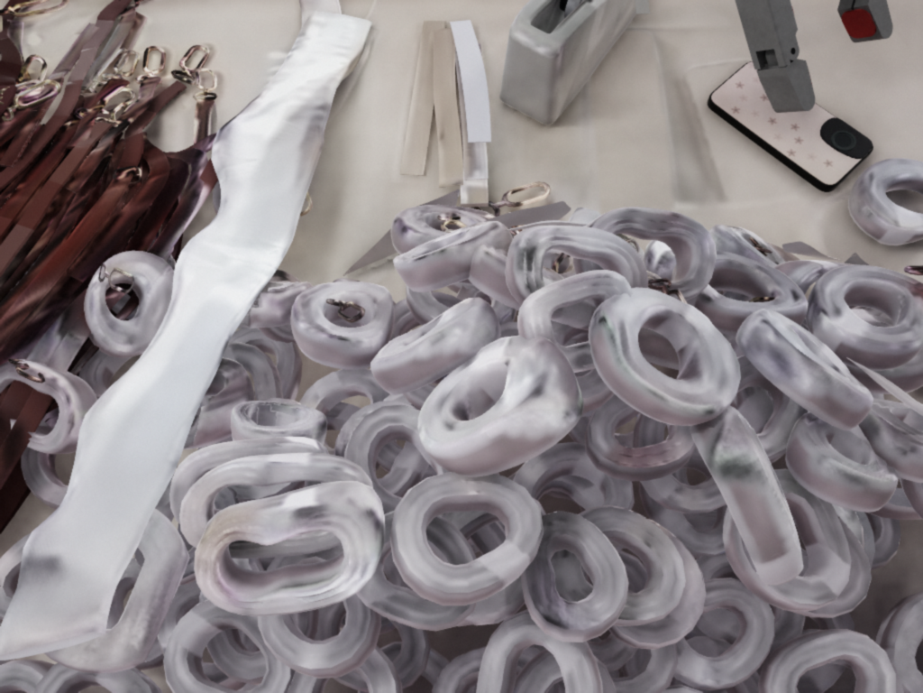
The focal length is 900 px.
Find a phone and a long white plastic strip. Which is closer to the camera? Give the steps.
Phone: pixel (814, 138), depth: about 89.1 cm
Long white plastic strip: pixel (117, 427), depth: about 67.6 cm
Compare the depths: 67.6 < 89.1
Closer to the camera: long white plastic strip
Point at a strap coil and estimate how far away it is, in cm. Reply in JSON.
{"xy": [815, 464], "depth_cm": 58.4}
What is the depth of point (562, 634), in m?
0.54
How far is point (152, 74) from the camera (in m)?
0.94
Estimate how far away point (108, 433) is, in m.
0.67
